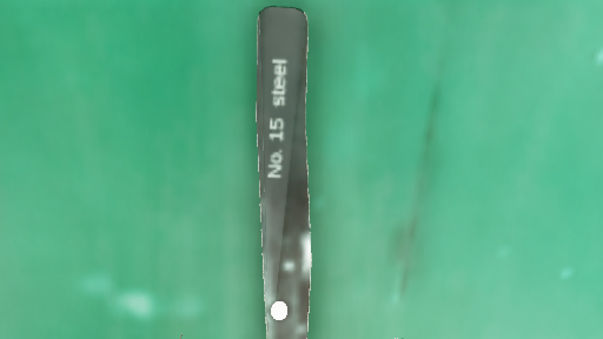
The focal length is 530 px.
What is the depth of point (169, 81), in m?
0.117
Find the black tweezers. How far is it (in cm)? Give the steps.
Location: (276, 82)
Opposite edges: (259, 172), (307, 171)
Size in pixels = sqrt((307 - 259)^2 + (172 - 171)^2) = 48 px
Actual size: about 1.1 cm
Depth = focal length * actual size / size in pixels = 530 * 1.1 / 48 = 12.1 cm
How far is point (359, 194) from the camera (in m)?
0.130
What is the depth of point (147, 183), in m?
0.127
